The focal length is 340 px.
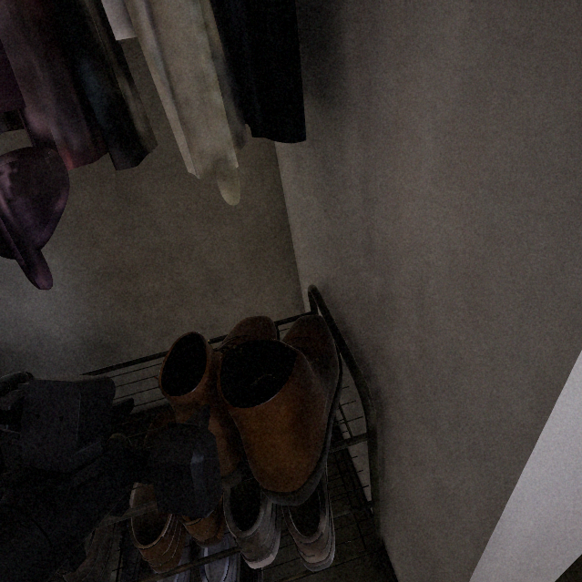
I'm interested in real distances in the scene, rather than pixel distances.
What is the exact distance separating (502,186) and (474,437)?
166mm

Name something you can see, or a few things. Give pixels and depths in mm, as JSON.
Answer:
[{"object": "dark shirt", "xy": [118, 99], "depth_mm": 311}, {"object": "gray long garment", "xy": [190, 44], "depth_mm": 251}, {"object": "shoe rack", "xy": [328, 318], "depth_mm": 535}, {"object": "light gray shirt", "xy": [115, 15], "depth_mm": 266}, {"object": "brown boot", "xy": [273, 403], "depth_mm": 318}]

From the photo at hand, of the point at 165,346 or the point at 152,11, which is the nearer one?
the point at 152,11

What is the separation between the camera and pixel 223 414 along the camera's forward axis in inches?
15.30

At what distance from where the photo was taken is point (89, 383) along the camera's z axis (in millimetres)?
233

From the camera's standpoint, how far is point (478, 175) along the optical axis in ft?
0.517

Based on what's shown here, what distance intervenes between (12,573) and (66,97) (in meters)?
0.306

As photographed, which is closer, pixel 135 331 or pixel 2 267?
pixel 2 267

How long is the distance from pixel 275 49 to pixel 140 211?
610mm

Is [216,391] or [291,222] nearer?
[216,391]

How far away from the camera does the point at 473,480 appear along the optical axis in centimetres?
24.2

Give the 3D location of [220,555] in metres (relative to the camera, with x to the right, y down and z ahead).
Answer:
(-0.116, 0.438, 0.561)

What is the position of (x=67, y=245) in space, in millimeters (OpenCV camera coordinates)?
(-502, -102, 763)

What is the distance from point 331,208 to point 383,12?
9.08 inches

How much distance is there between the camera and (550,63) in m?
0.112

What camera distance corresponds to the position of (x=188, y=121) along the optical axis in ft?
0.912

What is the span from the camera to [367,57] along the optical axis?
232 mm

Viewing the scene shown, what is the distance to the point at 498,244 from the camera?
156 mm
